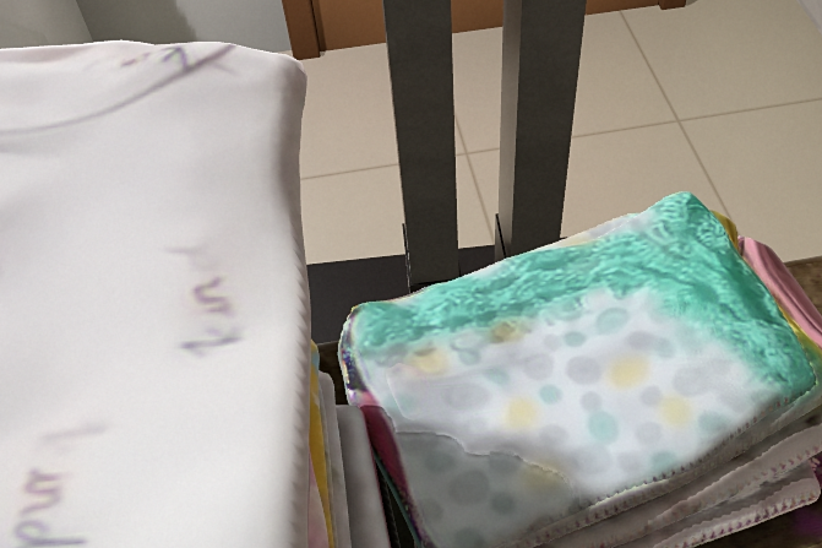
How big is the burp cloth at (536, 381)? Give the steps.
Actual size ≈ 15.8 cm
Edges: (373, 453), (764, 282)
Size in the image = √((764 - 373)² + (453 - 282)²) = 427 px
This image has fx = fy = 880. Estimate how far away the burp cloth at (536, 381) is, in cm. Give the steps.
Distance = focal length · actual size / size in the image = 880 · 15.8 / 427 = 32.6 cm
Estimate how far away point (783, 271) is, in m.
0.357
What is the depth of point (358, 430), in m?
0.298
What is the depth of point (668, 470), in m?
0.295
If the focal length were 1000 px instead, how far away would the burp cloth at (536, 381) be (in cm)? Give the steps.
Distance = focal length · actual size / size in the image = 1000 · 15.8 / 427 = 37.0 cm
